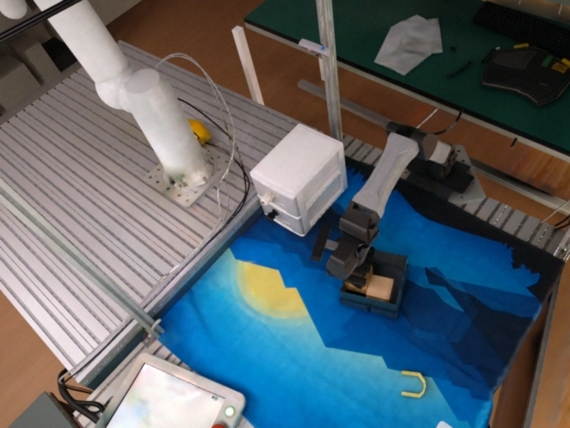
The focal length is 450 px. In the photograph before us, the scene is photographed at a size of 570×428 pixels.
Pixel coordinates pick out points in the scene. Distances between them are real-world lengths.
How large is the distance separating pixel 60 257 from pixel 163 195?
368 millimetres

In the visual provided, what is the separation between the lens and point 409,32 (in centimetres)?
186.7

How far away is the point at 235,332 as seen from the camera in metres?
1.24

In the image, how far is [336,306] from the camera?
1.23 m

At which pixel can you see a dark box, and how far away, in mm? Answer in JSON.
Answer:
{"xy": [358, 306], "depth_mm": 1191}

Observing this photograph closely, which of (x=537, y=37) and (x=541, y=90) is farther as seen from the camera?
(x=537, y=37)

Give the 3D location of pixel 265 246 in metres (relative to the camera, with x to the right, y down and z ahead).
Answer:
(-0.059, 0.100, 1.382)

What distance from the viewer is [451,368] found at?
1.08 meters

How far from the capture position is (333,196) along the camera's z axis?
4.720ft

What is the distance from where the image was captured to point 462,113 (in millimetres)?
1603

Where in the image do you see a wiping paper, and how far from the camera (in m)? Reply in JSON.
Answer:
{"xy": [404, 54], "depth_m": 1.784}

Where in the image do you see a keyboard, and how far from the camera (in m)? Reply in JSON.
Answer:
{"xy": [521, 24], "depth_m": 1.754}

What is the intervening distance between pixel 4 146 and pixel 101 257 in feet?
2.61

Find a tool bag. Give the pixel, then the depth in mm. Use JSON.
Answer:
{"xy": [539, 74], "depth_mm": 1561}

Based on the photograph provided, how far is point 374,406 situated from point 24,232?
1229mm

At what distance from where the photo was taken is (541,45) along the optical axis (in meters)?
1.66

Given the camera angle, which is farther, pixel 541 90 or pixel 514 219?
pixel 541 90

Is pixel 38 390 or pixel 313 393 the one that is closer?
pixel 313 393

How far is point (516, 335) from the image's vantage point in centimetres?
110.3

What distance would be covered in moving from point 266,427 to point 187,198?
720 millimetres

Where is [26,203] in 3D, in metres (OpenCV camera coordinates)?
(-0.451, -0.019, 0.784)
